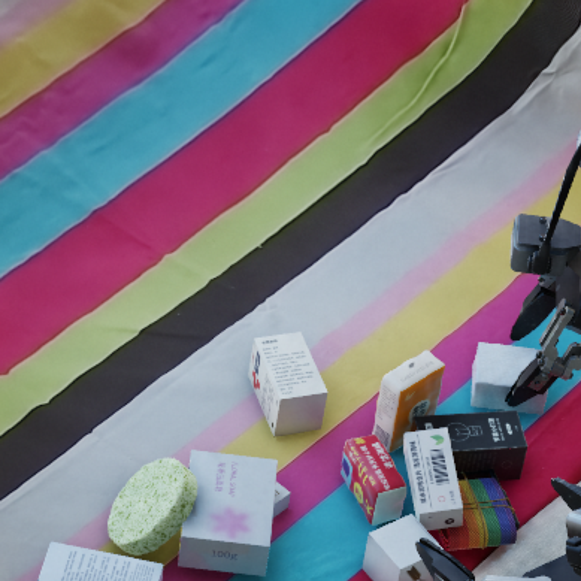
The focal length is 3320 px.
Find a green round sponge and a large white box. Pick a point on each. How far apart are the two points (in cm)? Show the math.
Green round sponge: at (139, 504), depth ≈ 245.9 cm
Large white box: at (239, 490), depth ≈ 246.7 cm
Offset in the image plane ≈ 7.4 cm
Depth offset = 246.7 - 245.9 = 0.8 cm
Straight-line distance = √(offset in the image plane² + depth offset²) = √(7.4² + 0.8²) = 7.4 cm
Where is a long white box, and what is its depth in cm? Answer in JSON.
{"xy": [73, 569], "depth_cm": 240.7}
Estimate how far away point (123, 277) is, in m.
2.67
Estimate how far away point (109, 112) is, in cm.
273.3
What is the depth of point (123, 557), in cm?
242.2
